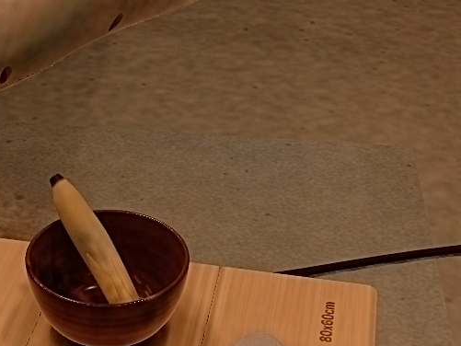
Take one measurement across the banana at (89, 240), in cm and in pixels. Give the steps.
True size ≈ 3.0 cm
Opposite edges: (77, 248), (106, 231)
Size in the image = √((106 - 77)² + (248 - 231)²) = 34 px
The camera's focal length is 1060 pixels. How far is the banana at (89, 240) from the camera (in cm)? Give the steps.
Distance = focal length · true size / size in the image = 1060 · 3.0 / 34 = 93.5 cm
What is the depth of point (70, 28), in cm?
51.8
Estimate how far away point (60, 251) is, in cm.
96.7
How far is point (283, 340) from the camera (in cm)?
94.3
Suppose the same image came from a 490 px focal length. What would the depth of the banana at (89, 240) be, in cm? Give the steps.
Distance = focal length · true size / size in the image = 490 · 3.0 / 34 = 43.2 cm
